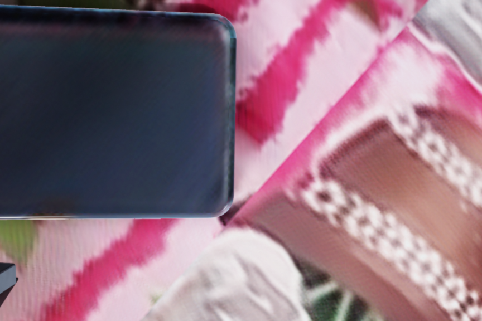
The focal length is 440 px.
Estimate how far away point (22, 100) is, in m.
0.157
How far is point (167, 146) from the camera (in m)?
0.164
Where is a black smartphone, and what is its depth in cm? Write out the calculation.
Pixel: (10, 153)
Edge pixels: (89, 8), (89, 219)
Size in the image = 219 − 8 = 211 px
Physical size ≈ 7.7 cm
Depth = focal length × physical size ÷ size in the image = 440 × 7.7 ÷ 211 = 16.1 cm
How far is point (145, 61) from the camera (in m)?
0.160
